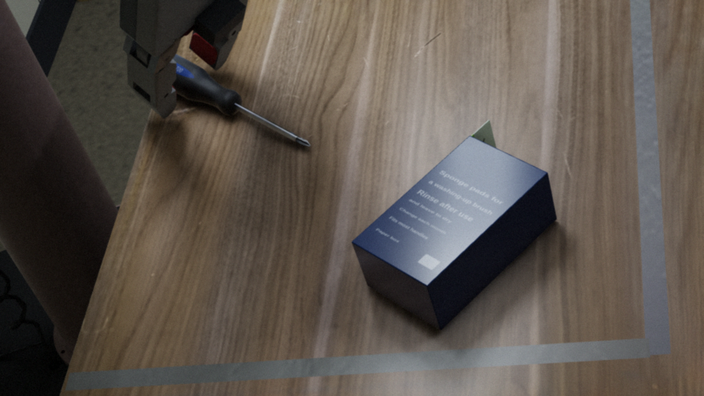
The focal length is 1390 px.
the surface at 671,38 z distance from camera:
4.1 ft
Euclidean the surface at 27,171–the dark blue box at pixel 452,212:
2.6 ft
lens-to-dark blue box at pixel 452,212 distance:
3.6 ft
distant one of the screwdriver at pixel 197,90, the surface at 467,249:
the screwdriver at pixel 197,90
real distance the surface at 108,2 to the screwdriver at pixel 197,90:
5.9 ft
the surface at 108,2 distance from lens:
10.0 ft
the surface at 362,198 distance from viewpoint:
4.0 ft
